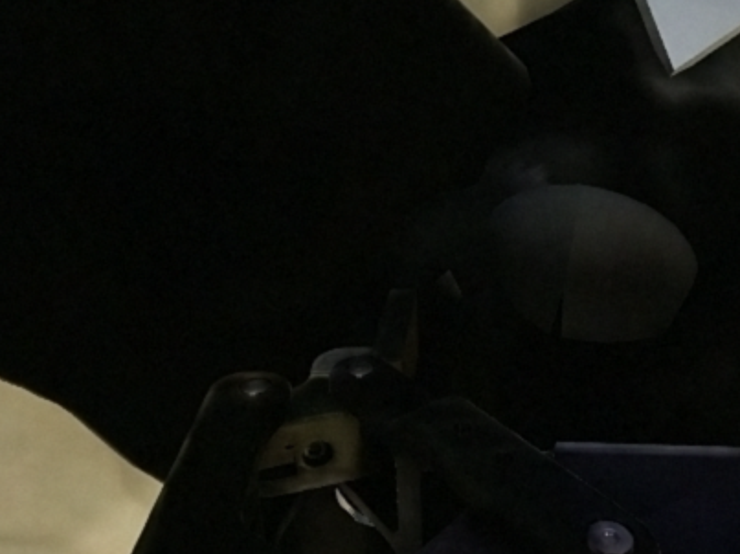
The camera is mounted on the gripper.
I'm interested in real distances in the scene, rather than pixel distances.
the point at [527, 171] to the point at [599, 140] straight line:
0.021 meters
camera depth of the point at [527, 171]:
0.164 meters
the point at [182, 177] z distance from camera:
0.149 meters
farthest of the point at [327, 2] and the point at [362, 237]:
the point at [362, 237]
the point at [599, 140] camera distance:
0.160 meters
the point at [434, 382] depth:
0.179 meters
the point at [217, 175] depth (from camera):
0.153 meters
